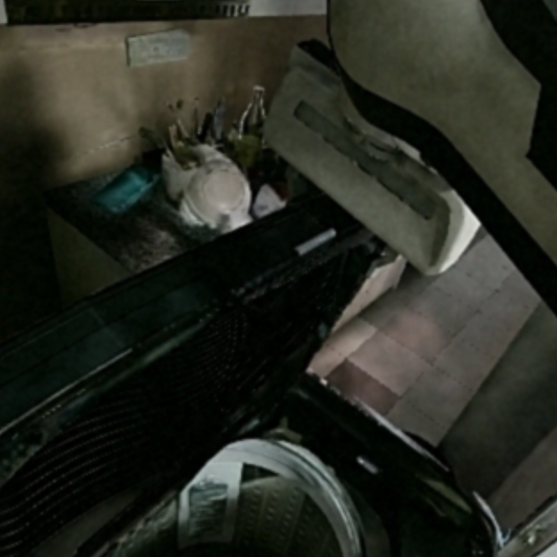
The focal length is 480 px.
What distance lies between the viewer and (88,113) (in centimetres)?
140.0

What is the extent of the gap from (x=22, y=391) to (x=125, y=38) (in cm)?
135.3

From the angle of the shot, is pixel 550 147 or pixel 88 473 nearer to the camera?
pixel 550 147

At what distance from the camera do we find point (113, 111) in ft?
4.78

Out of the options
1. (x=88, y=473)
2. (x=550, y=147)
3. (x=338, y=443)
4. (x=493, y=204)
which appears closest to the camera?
(x=550, y=147)

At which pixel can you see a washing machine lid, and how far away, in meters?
[63, 448], 0.333 meters

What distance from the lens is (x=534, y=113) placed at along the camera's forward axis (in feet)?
0.51

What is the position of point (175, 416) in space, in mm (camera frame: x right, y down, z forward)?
(-101, 139, 469)

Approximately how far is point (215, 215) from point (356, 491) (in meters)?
0.86

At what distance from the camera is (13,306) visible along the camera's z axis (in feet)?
4.98

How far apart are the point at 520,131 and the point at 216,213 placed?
1268 mm

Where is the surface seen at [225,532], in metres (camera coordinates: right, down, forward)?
(-0.129, 0.630, 1.138)

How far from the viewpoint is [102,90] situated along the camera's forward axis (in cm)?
139.9

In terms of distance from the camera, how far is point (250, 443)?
2.911 feet

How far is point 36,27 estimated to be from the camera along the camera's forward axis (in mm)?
1195

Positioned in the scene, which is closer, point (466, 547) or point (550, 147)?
point (550, 147)

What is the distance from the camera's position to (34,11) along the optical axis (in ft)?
2.84

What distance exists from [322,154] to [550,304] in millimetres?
266
